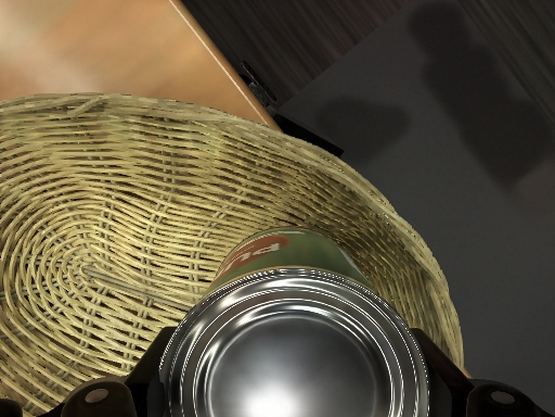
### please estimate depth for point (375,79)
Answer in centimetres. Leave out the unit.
116.7

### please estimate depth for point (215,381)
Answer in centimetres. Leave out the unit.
9.7

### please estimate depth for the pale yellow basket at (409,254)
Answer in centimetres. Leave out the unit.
14.8

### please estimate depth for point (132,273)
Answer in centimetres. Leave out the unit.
18.1

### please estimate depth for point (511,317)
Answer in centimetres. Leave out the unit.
121.4

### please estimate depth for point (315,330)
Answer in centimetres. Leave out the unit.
9.6

